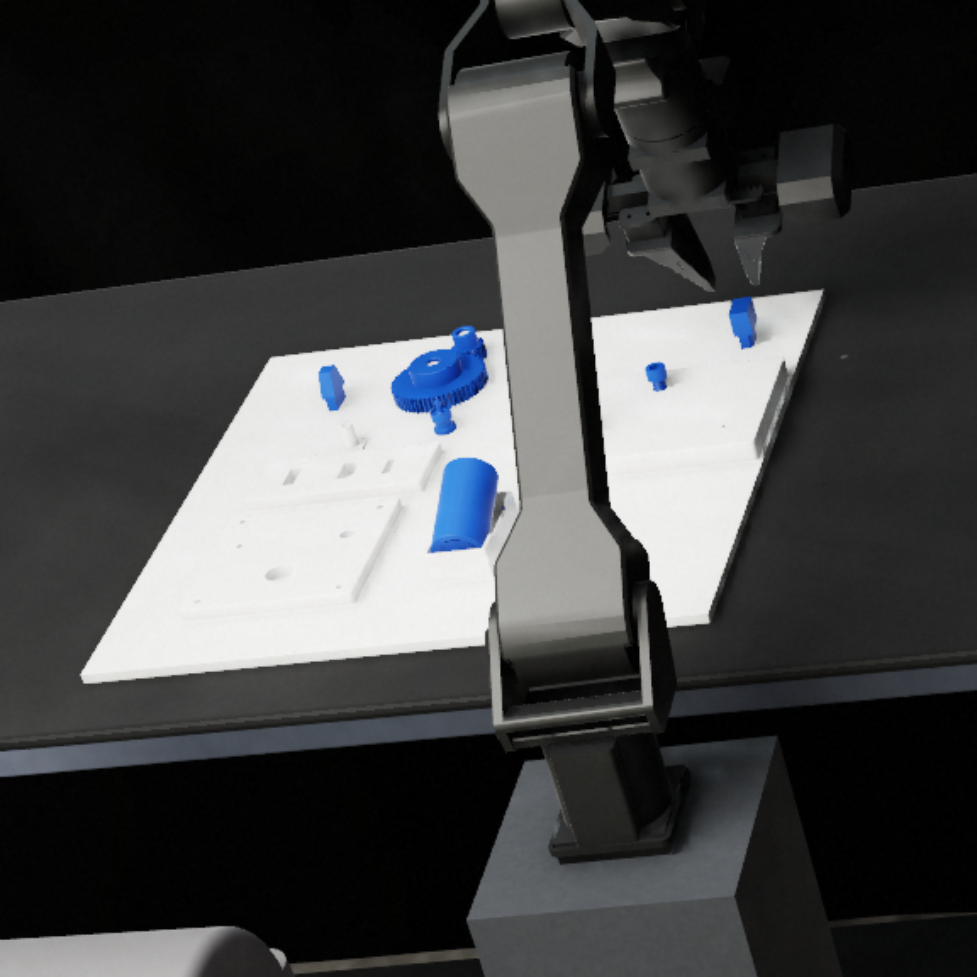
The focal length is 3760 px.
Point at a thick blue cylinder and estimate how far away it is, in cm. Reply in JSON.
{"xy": [457, 504], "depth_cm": 217.6}
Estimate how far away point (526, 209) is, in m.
1.900
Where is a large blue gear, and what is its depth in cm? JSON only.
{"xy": [457, 374], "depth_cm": 238.9}
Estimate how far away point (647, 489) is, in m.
2.219
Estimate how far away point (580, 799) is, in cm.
188.3
